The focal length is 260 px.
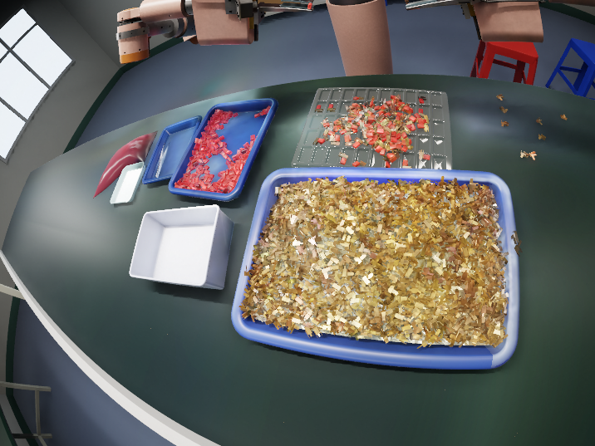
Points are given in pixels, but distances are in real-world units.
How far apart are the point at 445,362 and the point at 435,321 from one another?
0.166ft

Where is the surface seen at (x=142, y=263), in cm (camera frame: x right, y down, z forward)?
(-29.4, 7.7, 43.8)

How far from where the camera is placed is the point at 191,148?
53.5 cm

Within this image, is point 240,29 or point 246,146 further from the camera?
point 246,146

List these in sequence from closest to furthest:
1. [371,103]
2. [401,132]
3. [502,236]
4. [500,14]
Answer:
[500,14] → [502,236] → [401,132] → [371,103]

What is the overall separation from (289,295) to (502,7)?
0.45 metres

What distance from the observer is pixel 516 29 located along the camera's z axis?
0.548ft

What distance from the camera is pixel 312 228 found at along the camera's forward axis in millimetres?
349

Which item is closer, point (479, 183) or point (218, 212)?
point (479, 183)

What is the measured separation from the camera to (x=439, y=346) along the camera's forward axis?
26.4 centimetres

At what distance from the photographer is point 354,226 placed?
32.4 cm

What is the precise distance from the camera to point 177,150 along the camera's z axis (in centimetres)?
58.9

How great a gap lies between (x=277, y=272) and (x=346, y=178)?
0.543 ft

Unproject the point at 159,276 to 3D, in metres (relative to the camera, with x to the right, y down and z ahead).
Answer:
(-0.267, 0.104, 0.456)

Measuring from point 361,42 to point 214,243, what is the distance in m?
0.70

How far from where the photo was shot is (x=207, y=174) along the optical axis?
49.7 cm

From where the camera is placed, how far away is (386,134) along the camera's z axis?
40.3 centimetres
